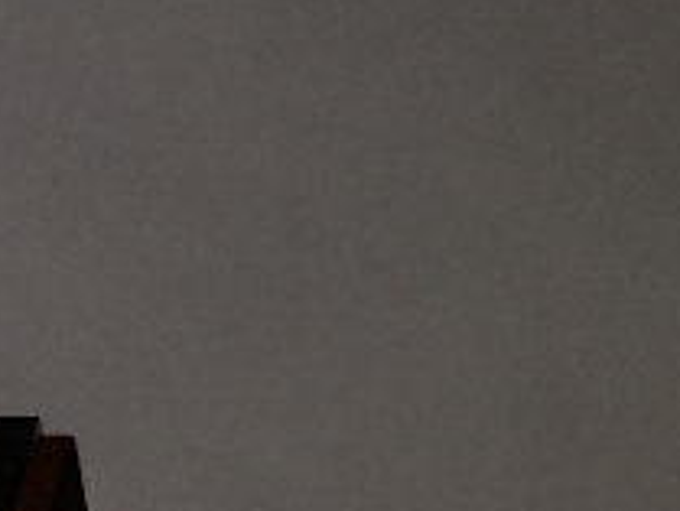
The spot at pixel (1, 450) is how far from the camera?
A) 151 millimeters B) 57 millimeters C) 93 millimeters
A)

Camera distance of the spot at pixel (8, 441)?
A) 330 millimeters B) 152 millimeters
B)

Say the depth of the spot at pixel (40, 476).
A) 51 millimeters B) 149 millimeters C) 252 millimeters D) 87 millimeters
B)

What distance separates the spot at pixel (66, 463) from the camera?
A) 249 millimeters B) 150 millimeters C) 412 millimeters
B)

